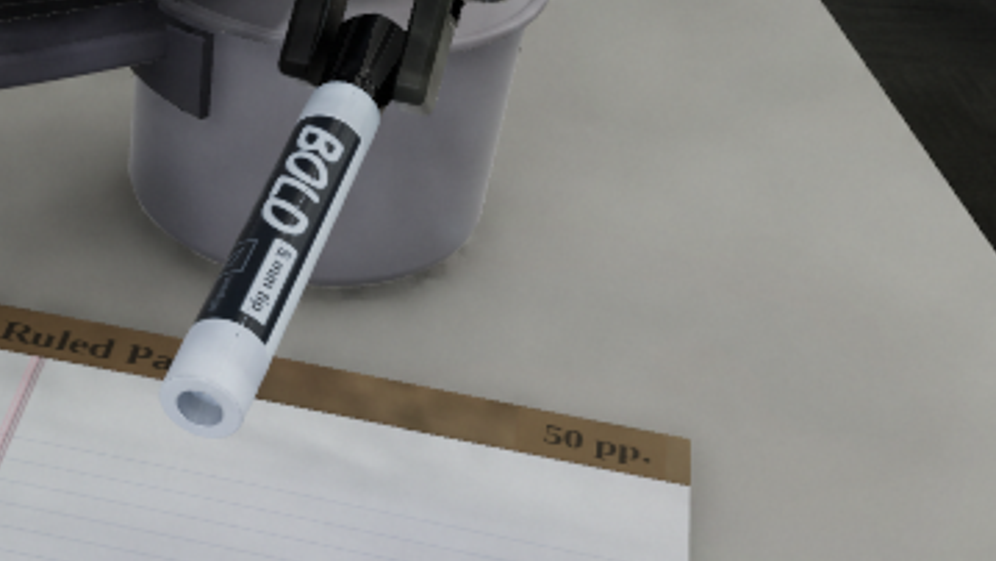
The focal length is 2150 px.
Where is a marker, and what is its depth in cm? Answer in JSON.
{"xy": [331, 134], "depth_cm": 45.1}
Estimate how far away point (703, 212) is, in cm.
72.0
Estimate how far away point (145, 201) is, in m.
0.673
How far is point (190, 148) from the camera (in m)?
0.642
